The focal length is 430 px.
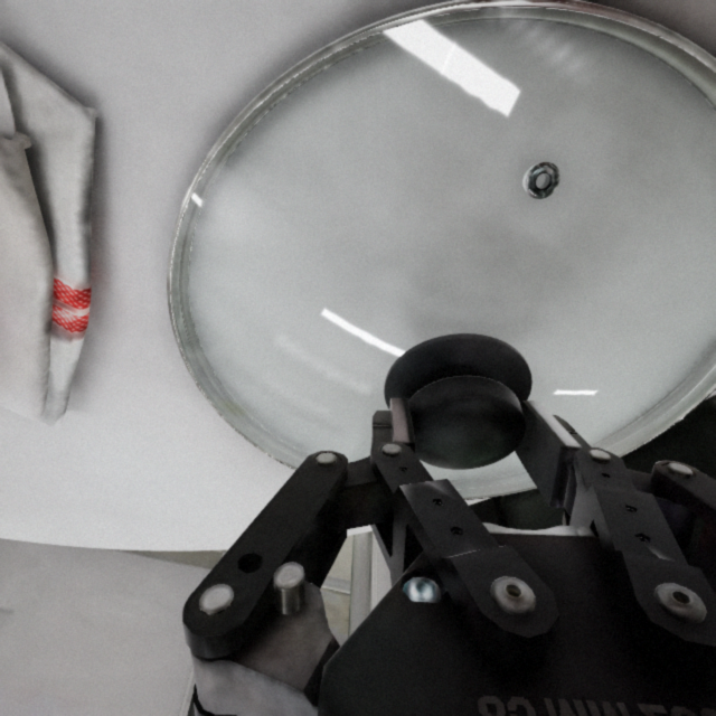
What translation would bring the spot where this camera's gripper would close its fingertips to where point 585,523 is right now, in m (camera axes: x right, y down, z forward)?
(0.015, 0.015, -0.067)

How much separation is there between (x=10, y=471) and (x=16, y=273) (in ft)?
0.703

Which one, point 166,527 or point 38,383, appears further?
point 166,527

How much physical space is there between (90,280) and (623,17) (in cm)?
19.0

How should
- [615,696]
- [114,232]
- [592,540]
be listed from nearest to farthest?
[615,696]
[592,540]
[114,232]

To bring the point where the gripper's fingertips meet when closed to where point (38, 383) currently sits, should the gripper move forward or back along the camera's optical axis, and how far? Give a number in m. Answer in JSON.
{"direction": "forward", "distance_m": 0.027}

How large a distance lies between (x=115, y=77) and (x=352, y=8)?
7.6cm

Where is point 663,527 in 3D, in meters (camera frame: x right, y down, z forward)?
(0.061, 0.034, 0.085)

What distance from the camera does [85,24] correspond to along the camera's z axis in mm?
124

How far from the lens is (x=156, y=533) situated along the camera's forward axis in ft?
1.150

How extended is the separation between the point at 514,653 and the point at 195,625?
0.162 feet

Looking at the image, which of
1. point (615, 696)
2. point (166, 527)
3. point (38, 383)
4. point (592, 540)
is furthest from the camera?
point (166, 527)

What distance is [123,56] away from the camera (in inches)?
5.09

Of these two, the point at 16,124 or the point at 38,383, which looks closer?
the point at 16,124

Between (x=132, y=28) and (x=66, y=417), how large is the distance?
0.212m

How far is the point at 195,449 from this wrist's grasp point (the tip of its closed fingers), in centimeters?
17.6

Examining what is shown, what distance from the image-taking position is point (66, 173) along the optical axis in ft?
0.465

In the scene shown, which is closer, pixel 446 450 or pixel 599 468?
pixel 599 468

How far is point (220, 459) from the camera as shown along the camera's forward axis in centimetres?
27.4

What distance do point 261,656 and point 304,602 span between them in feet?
0.039

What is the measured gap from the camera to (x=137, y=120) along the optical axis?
0.141 meters

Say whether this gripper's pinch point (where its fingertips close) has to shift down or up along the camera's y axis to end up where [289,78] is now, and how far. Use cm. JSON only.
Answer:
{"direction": "up", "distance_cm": 10.3}

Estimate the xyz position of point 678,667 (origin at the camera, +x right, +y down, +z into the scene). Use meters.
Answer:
(0.046, 0.045, 0.062)

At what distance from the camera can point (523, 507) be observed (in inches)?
18.05

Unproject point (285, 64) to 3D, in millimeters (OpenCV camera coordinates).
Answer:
(-22, -89, 129)

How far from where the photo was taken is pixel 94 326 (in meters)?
0.202

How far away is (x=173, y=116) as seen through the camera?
140 mm
